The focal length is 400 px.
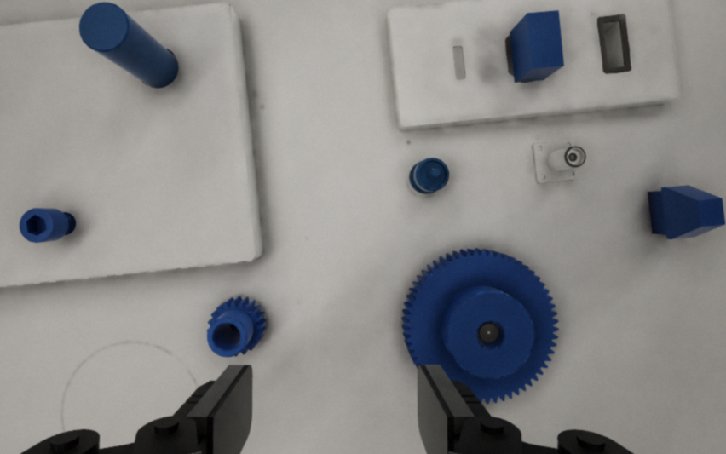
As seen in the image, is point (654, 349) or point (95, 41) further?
point (654, 349)

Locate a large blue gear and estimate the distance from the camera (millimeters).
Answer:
(443, 332), 163 millimeters

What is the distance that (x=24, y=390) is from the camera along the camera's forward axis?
17.3 cm

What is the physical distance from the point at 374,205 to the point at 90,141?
0.390 feet

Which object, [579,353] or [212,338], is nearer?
[212,338]

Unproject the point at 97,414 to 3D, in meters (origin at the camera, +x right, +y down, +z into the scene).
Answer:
(-0.116, 0.080, 0.175)

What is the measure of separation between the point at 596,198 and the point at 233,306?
0.529ft

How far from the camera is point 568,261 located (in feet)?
0.587

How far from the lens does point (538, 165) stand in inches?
6.86

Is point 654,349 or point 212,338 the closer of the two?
point 212,338

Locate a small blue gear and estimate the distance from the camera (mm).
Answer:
(239, 307), 164 mm

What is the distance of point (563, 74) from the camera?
0.166 m

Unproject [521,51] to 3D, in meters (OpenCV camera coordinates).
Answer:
(0.062, -0.070, 0.155)

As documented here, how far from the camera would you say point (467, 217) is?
6.93 inches

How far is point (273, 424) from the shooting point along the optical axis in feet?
0.583

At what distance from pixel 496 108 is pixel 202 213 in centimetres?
12.8

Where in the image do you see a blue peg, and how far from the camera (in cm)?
(114, 37), 11.9 cm

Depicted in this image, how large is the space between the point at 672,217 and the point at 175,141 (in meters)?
0.201

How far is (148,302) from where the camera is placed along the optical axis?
17.3 centimetres

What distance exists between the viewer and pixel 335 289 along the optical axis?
176mm
